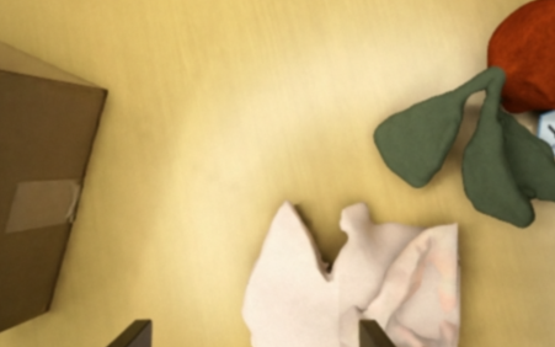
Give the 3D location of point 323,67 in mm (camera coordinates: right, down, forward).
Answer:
(46, -108, 333)

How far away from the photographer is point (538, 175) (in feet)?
0.830

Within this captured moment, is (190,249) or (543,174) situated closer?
(543,174)

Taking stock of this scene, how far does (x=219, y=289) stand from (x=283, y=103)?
22.6 centimetres

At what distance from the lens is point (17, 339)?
58.4 cm

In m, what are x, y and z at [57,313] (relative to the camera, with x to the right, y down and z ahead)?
(-0.341, 0.214, 0.535)

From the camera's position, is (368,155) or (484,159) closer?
(484,159)

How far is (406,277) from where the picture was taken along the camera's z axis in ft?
0.897

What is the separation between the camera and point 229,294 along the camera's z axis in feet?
1.298

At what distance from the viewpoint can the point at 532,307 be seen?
0.274 metres

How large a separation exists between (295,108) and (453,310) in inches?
8.83

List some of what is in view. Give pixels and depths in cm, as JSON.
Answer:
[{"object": "red radish plush", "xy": [519, 166], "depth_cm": 25.6}]

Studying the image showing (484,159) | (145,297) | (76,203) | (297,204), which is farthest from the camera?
(76,203)

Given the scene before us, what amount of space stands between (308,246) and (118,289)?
0.311 meters

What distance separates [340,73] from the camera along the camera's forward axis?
0.326 metres

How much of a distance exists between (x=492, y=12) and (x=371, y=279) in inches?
9.49

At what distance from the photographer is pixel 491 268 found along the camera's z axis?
0.932 ft

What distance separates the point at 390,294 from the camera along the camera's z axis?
0.896 ft
